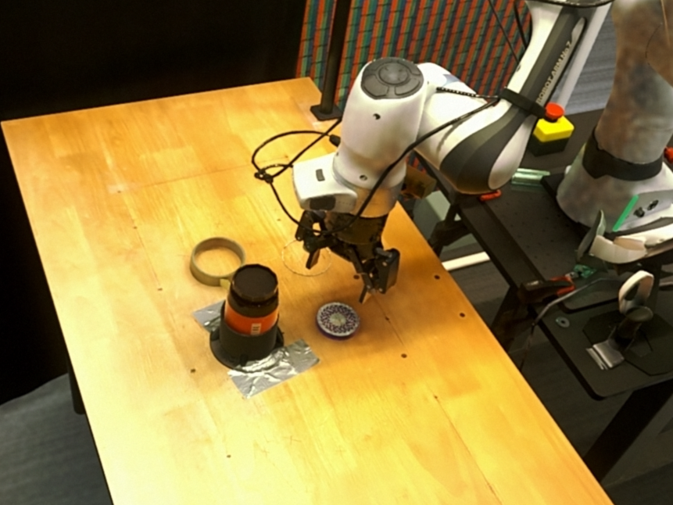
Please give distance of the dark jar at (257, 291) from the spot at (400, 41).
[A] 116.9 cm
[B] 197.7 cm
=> [A] 116.9 cm
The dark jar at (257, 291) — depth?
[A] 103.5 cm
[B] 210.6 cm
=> [A] 103.5 cm
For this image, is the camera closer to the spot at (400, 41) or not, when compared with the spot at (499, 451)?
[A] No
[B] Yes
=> [A] No
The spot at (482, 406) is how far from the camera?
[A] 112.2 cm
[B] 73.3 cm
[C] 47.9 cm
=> [A] 112.2 cm
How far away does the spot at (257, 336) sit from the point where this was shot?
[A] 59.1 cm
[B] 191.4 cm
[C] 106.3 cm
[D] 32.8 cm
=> [C] 106.3 cm
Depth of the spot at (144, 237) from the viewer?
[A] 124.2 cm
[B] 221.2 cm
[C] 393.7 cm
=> [A] 124.2 cm
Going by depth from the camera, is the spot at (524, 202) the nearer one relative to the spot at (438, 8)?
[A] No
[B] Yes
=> [B] Yes
